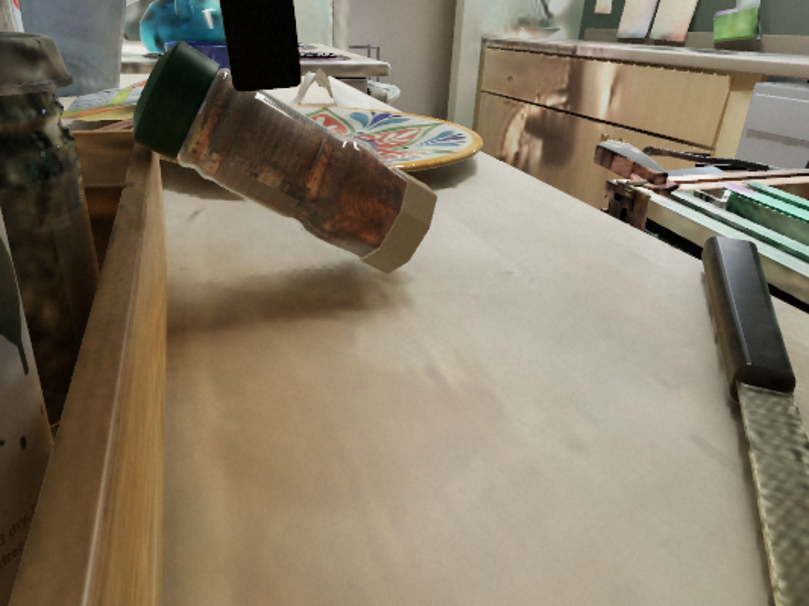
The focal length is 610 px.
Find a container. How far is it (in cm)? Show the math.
Position in the image: (245, 131)
Edges: (197, 114), (423, 236)
Size in the image = sqrt((423 - 197)^2 + (236 - 114)^2) = 257 px
Real size ≈ 9.6 cm
Distance from the camera = focal length * real size / size in the image = 610 * 9.6 / 257 = 22.8 cm
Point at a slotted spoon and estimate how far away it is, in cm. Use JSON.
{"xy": [753, 372], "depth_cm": 17.5}
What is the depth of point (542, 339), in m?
0.21
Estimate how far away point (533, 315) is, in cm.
23.3
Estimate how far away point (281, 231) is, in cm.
31.0
